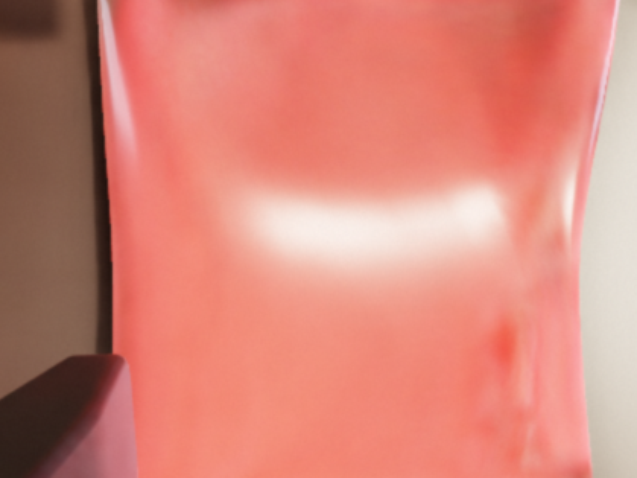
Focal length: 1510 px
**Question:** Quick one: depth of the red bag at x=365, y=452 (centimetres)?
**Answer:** The distance from the camera to the red bag at x=365, y=452 comes out to 15.0 cm.

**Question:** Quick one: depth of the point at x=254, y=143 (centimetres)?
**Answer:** The distance from the camera to the point at x=254, y=143 comes out to 13.2 cm.

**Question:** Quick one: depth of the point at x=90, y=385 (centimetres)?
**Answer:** The distance from the camera to the point at x=90, y=385 comes out to 9.8 cm.

